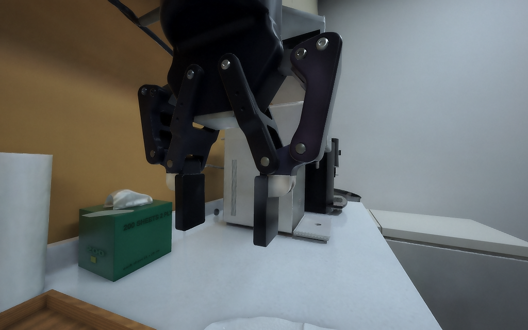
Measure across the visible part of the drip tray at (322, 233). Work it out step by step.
Actual size ≈ 9.8 cm
Edges: (296, 225), (330, 230)
Size in pixels = sqrt((330 - 296)^2 + (230 - 225)^2) = 34 px
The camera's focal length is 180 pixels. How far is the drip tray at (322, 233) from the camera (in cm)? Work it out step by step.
Depth = focal length * actual size / size in pixels = 180 * 9.8 / 34 = 51.9 cm
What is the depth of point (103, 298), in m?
0.26
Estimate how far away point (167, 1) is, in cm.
8.5
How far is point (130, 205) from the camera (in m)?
0.35
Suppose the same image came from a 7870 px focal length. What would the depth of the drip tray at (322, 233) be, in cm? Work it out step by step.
Depth = focal length * actual size / size in pixels = 7870 * 9.8 / 34 = 2268.4 cm
